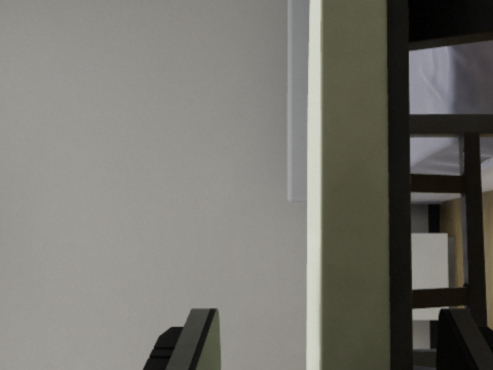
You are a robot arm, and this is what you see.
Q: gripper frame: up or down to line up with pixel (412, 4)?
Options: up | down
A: up
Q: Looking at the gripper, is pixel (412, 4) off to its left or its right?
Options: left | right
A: right
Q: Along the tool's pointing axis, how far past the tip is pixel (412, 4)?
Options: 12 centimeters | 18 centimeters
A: 12 centimeters
